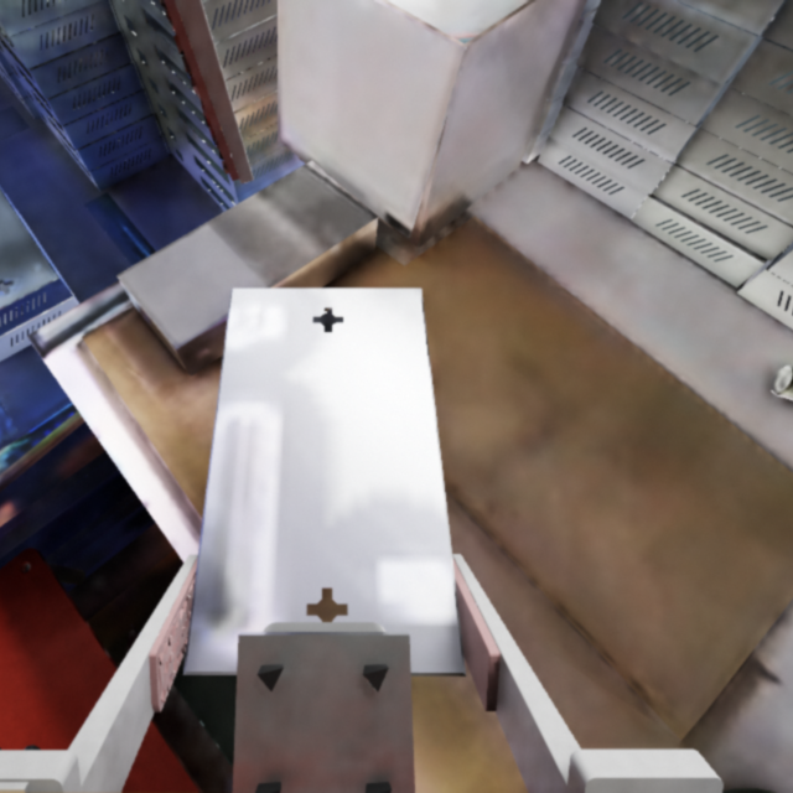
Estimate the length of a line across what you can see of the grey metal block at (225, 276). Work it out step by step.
Actual size: about 17.2 cm
Edges: (151, 327), (350, 192)
Apparent size = sqrt((350 - 151)^2 + (327 - 192)^2) = 240 px
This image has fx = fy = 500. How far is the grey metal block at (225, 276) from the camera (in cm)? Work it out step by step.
Distance from the camera = focal length * actual size / apparent size = 500 * 17.2 / 240 = 35.8 cm
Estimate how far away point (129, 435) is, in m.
0.33
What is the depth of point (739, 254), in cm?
35.9
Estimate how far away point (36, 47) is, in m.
0.44
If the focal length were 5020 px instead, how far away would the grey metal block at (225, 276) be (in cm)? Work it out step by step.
Distance from the camera = focal length * actual size / apparent size = 5020 * 17.2 / 240 = 359.8 cm
